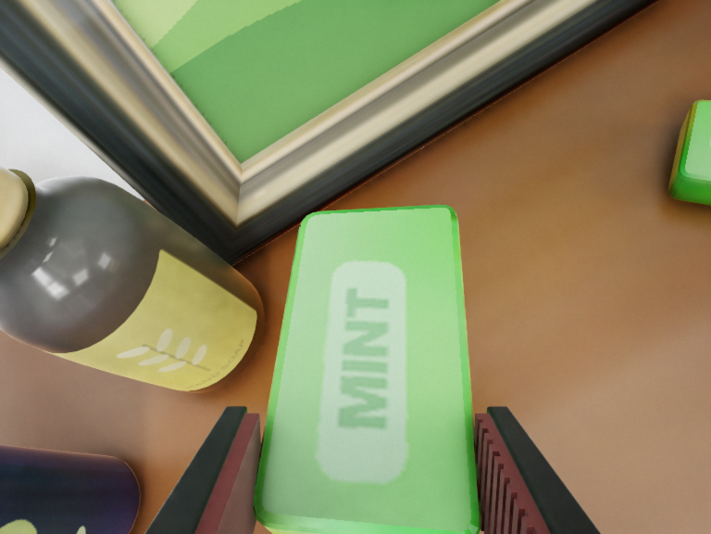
- forward end effector travel left to the pump bottle at [110, 307] (cm): 8.4
- L/R of the pump bottle at [110, 307] w.r.t. gripper: left
- the pump bottle at [110, 307] up/down from approach axis (gripper frame) (cm; count down as positive): -0.9
